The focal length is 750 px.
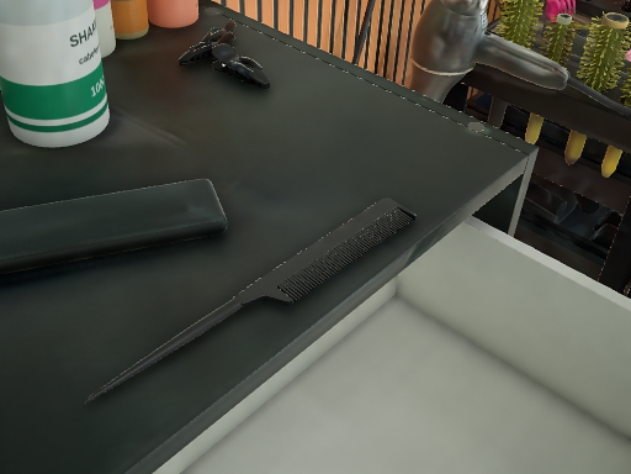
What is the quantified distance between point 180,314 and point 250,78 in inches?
10.39

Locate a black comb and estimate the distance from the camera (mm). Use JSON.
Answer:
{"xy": [377, 219], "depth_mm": 478}

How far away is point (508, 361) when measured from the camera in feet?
2.052

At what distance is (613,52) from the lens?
0.908 metres

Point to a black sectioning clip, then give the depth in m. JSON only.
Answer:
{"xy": [197, 52], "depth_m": 0.629}

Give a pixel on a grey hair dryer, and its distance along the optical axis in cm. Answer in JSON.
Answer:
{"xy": [450, 51], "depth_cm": 93.1}

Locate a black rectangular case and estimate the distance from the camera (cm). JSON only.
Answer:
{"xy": [157, 207], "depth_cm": 45.9}

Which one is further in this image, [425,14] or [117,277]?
[425,14]

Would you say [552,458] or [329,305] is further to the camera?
[552,458]

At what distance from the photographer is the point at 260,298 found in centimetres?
41.9

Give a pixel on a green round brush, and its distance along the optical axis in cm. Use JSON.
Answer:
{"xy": [606, 33], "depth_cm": 89.6}

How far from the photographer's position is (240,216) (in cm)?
47.9

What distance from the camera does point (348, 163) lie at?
53.2 cm

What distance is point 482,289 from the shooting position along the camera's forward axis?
0.607 metres

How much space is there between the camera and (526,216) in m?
1.172

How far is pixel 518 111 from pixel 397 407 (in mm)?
674

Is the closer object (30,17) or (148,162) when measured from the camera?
(30,17)

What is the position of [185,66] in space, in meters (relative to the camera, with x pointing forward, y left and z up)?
(0.631, 0.110, 0.144)

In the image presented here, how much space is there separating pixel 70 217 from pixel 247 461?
8.74 inches

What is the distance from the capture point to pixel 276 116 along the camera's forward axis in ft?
1.889

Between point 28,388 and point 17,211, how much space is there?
12.7cm

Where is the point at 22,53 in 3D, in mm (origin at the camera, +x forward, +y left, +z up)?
(480, 188, 118)
